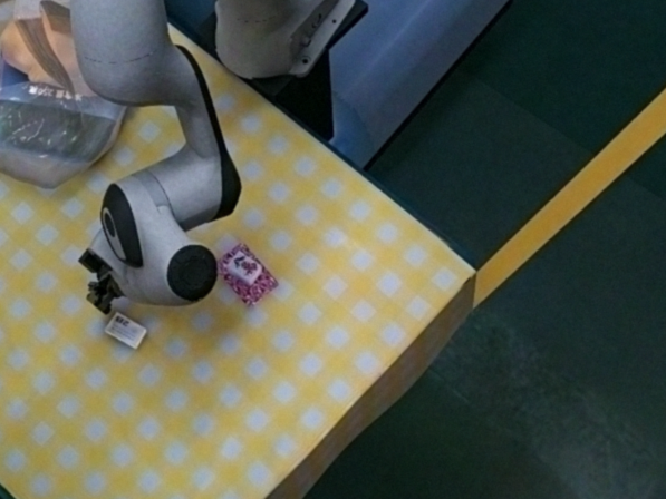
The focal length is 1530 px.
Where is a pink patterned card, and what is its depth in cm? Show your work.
Location: (251, 293)
Endpoints: (227, 252), (264, 297)
Size in pixels = √((264 - 227)² + (297 - 252)²) = 58 px
Real size ≈ 8.8 cm
Depth = focal length · real size / size in pixels = 1530 · 8.8 / 58 = 232.1 cm
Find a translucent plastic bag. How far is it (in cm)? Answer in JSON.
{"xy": [63, 117], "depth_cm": 218.5}
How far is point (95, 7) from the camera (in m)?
1.680
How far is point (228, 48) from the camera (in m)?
2.271
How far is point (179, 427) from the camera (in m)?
2.155
